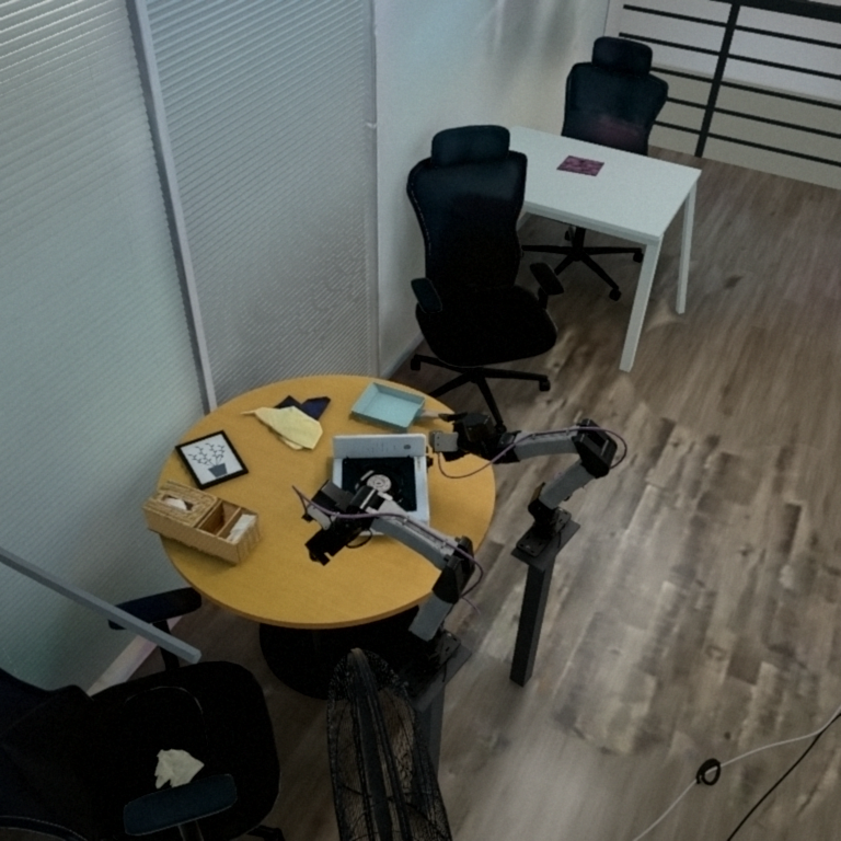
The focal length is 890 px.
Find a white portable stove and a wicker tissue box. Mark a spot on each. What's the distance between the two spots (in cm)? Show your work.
White portable stove: pixel (341, 445), depth ≈ 259.5 cm
Wicker tissue box: pixel (182, 531), depth ≈ 245.2 cm
Gap in the image plane ≈ 48.5 cm
Depth gap = 259.5 - 245.2 = 14.3 cm
Distance = √(gap in the image plane² + depth gap²) = √(48.5² + 14.3²) = 50.6 cm
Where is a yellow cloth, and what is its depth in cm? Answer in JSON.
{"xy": [294, 429], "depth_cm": 281.4}
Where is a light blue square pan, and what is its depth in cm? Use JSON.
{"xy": [378, 396], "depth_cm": 296.2}
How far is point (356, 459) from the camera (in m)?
2.631
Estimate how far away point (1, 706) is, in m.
2.196
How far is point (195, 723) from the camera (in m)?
2.381
